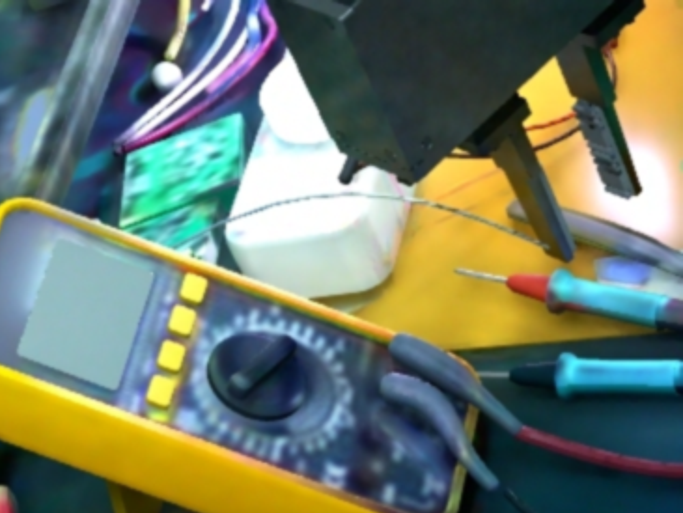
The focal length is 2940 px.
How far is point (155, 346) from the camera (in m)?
1.010
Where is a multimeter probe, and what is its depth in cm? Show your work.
Position in the image: (657, 372)
Edge pixels: (580, 358), (580, 393)
Size in pixels = 393 - 358 = 35 px
True size ≈ 1.3 cm
Distance = focal length * true size / size in pixels = 2940 * 1.3 / 35 = 109.2 cm
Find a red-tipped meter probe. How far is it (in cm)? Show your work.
Position in the image: (596, 303)
Edge pixels: (566, 311), (572, 274)
Size in pixels = sqrt((572 - 566)^2 + (311 - 274)^2) = 37 px
True size ≈ 1.4 cm
Distance = focal length * true size / size in pixels = 2940 * 1.4 / 37 = 111.2 cm
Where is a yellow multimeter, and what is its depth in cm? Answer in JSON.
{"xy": [196, 413], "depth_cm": 99.6}
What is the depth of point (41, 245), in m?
1.025
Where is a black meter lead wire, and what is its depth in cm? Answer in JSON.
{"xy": [523, 508], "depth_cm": 99.3}
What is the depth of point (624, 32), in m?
1.190
